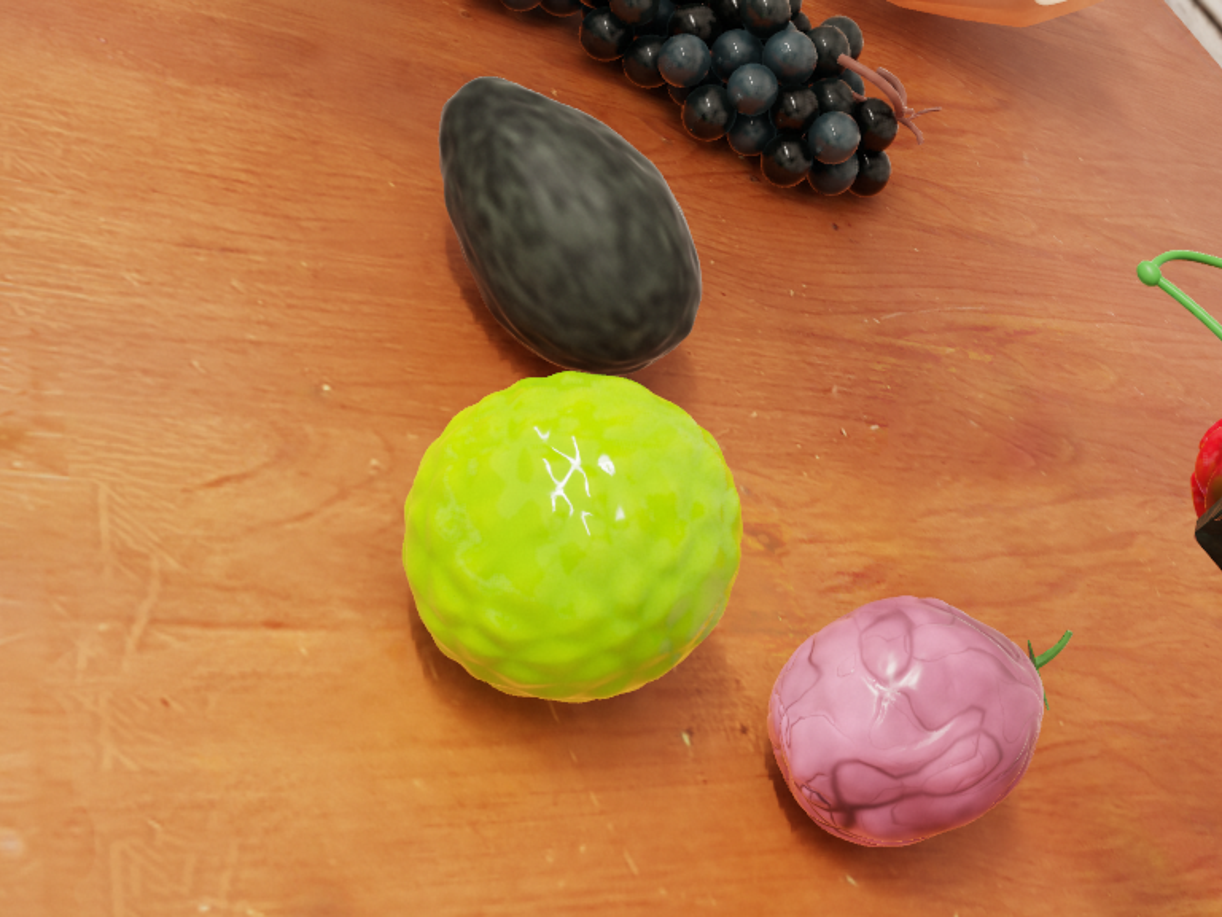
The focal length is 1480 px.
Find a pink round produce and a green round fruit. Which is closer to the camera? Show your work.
Pink round produce: at (874, 683), depth ~ 31.4 cm
Green round fruit: at (587, 500), depth ~ 28.5 cm
Depths: 28.5 < 31.4
Answer: green round fruit
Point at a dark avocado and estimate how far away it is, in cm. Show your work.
Pixel: (584, 300)
Edges: (493, 76), (639, 369)
Span in the image = sqrt((639 - 493)**2 + (369 - 76)**2) = 327 px
Actual span ~ 8.7 cm
Depth = focal length * actual span / span in the image = 1480 * 8.7 / 327 = 39.4 cm
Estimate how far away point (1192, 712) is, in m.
0.442
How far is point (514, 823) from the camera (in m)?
0.307
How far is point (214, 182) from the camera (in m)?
0.401
